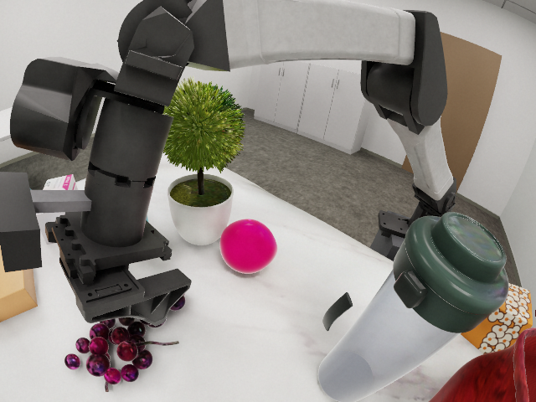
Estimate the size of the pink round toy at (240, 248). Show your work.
Physical size ≈ 7.1 cm
Opposite edges: (222, 258), (272, 233)
Size in pixels = √((272 − 222)² + (258 − 233)²) = 56 px
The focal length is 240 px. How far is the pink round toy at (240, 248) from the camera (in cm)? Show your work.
Depth = focal length × physical size / size in pixels = 240 × 7.1 / 56 = 30.4 cm
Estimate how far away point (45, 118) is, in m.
0.10
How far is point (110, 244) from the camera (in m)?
0.15
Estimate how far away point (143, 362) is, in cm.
18.1
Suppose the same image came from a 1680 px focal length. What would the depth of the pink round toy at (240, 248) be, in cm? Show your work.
Depth = focal length × physical size / size in pixels = 1680 × 7.1 / 56 = 213.0 cm
